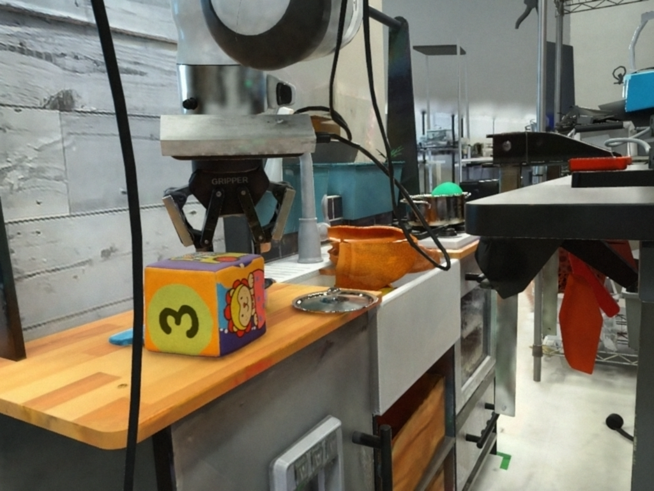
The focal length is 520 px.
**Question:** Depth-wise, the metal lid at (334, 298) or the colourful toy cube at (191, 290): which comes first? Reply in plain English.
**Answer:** The colourful toy cube is in front.

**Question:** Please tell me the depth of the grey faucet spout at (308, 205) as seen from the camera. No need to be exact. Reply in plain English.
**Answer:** 88 centimetres, roughly.

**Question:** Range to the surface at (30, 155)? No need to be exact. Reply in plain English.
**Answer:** 52 centimetres from the camera.

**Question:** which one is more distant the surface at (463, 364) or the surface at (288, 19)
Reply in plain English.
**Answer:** The surface at (463, 364), I'd say.

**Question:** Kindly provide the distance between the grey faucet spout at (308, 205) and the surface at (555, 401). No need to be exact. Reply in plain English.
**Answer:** approx 114 centimetres

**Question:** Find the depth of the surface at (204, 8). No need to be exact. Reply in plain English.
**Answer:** Close to 38 centimetres.

